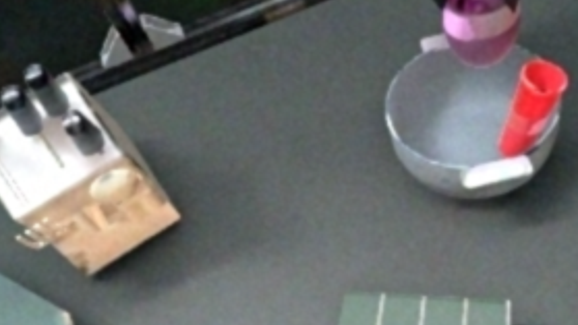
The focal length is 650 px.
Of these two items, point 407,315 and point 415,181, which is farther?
point 415,181

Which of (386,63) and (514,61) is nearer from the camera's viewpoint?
(514,61)

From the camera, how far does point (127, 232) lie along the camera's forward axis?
0.477 meters

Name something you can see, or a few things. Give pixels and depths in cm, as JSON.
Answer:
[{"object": "purple round toy", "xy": [485, 38], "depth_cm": 38.3}, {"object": "red cup", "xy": [539, 81], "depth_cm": 40.4}, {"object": "dark green striped block", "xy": [456, 321], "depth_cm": 35.3}]

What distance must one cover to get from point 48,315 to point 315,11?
344mm

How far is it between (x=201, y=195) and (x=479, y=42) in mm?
242

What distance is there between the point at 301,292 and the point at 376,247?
5.9 cm

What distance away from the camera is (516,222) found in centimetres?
42.0

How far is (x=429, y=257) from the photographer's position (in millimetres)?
423

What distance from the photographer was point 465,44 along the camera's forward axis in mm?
392

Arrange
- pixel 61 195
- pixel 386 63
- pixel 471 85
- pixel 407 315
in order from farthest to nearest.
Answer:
pixel 386 63
pixel 471 85
pixel 61 195
pixel 407 315

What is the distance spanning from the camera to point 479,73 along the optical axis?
481mm

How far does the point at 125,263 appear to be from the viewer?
490 millimetres

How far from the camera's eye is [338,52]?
0.567 m

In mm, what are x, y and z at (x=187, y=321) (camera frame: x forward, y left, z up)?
(446, 67, -107)

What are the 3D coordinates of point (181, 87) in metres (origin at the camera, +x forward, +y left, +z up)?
(0.592, 0.094, 0.066)

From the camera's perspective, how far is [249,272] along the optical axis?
1.495 feet

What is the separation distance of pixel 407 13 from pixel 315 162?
0.579ft
